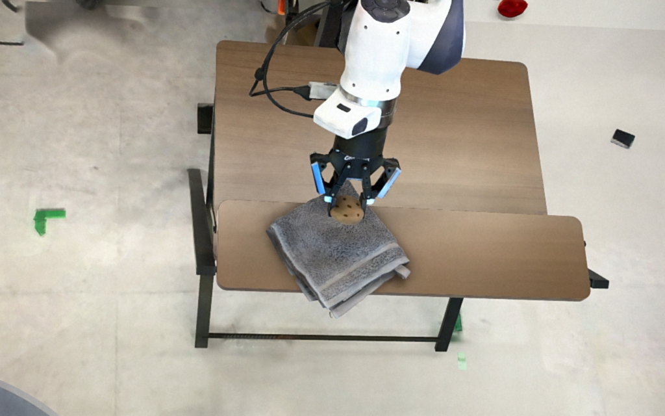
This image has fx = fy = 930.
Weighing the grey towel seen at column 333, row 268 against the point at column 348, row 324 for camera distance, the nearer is the grey towel seen at column 333, row 268.
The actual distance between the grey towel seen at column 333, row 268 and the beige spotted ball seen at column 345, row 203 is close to 0.11 m.
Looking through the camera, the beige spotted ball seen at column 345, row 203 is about 1.45 m away.
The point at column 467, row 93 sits 1.85 m from the camera.
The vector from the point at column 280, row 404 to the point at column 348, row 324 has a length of 0.27 m.
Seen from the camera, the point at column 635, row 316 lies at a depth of 2.50 m.
